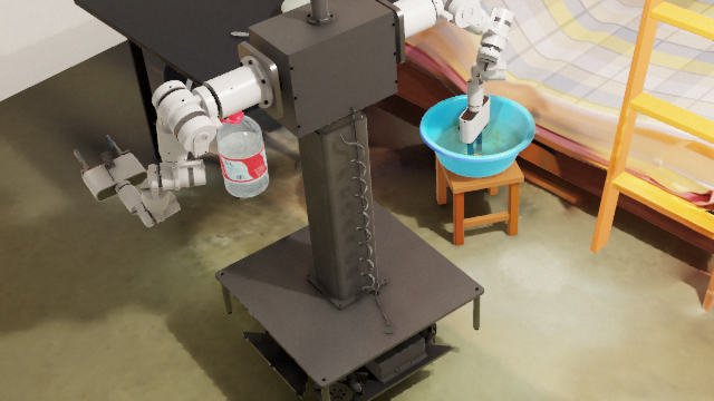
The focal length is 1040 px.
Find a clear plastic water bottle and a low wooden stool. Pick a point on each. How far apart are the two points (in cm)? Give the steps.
Clear plastic water bottle: at (249, 148), depth ≈ 367.7 cm
Low wooden stool: at (463, 185), depth ≈ 336.8 cm
Gap across the image ≈ 74.0 cm
Depth gap = 367.7 − 336.8 = 30.9 cm
Distance = √(gap across the image² + depth gap²) = √(74.0² + 30.9²) = 80.2 cm
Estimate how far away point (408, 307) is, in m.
2.912
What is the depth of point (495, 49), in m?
2.957
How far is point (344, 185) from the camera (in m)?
2.701
